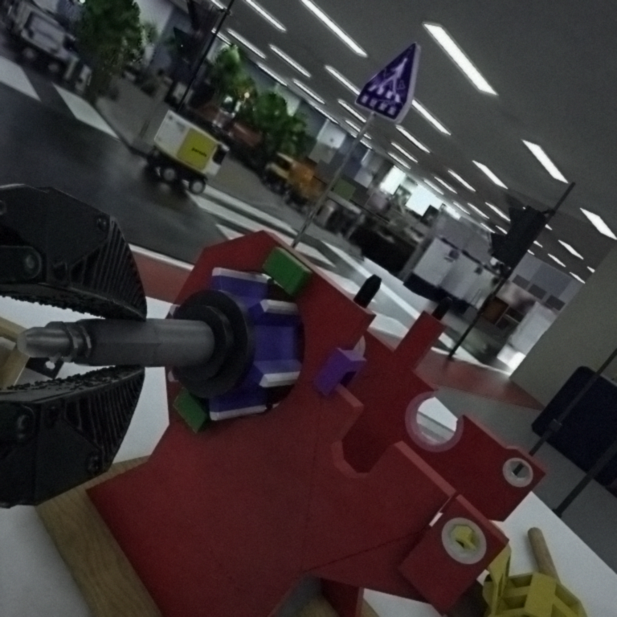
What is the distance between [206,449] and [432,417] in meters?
0.657

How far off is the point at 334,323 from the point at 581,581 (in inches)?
24.12

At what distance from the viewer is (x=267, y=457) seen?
23.7 cm

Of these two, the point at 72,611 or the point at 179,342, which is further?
the point at 72,611

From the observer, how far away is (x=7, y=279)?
0.108 metres

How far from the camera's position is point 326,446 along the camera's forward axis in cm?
22.1

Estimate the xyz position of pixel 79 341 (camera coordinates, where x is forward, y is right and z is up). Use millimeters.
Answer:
(170, -78, -11)

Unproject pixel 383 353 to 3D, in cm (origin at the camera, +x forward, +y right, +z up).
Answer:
(33.0, 5.0, -3.0)

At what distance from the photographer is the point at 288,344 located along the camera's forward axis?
9.72 inches

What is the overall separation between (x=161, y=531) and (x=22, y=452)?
18.1 centimetres

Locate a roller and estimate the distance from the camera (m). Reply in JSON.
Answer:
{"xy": [238, 329], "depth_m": 0.219}

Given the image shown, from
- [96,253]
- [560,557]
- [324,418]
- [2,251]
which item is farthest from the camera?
[560,557]

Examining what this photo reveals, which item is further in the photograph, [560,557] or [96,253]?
[560,557]

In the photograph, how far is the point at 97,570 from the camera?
26.7cm

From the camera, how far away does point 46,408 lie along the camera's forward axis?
12.2 cm

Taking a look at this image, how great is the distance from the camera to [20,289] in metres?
0.129

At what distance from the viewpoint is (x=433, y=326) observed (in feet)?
1.029

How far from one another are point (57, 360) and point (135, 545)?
6.45 inches
